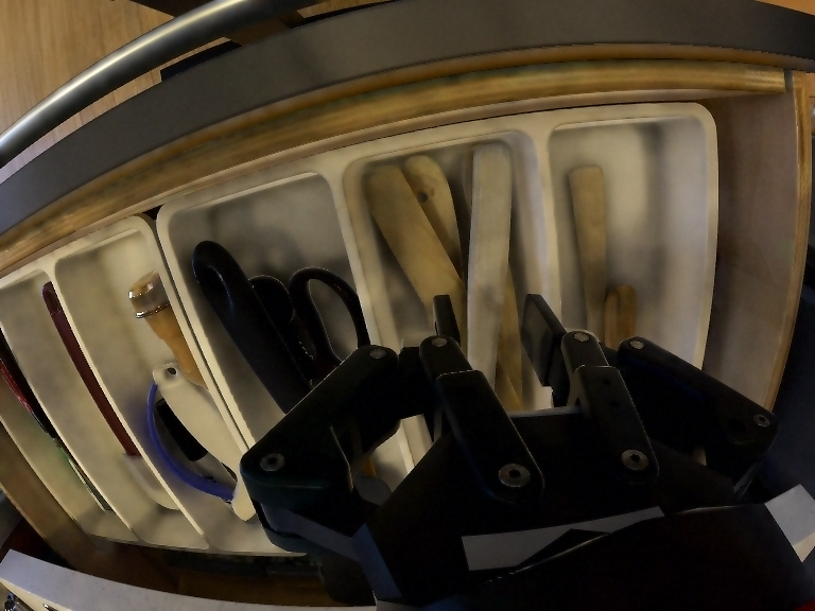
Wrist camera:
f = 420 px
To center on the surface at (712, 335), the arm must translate right.
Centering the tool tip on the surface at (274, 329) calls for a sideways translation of 106 mm to the left.
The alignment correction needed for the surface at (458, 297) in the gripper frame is 6 mm to the left and 10 mm down.
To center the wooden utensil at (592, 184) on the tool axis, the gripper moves 69 mm to the right and 49 mm up.
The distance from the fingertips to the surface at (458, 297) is 44 mm.
